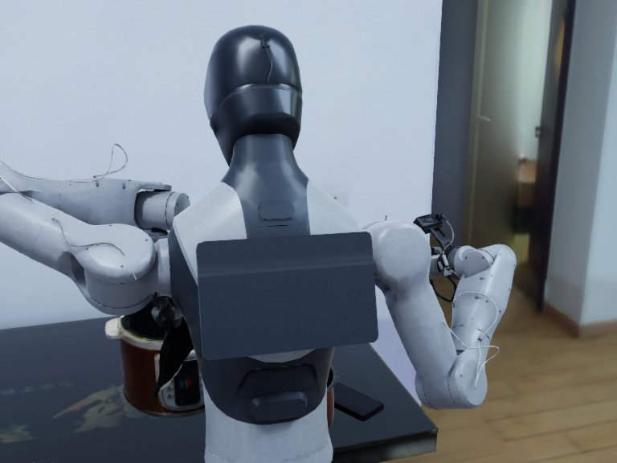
Q1. So how far away from us is the thin black sheet at (177, 342) in this picture in centimetres? Format: JSON
A1. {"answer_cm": 148.7}

Q2. So how far away from us is the black phone at (360, 406) in this picture in centimetres? Format: JSON
A2. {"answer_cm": 169.0}

Q3. So how far away from us is pixel (138, 182) in this picture in centimetres? Format: JSON
A3. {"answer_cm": 133.0}

Q4. So how far away from us is pixel (249, 240) in this picture in centimetres? Format: JSON
A4. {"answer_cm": 103.4}

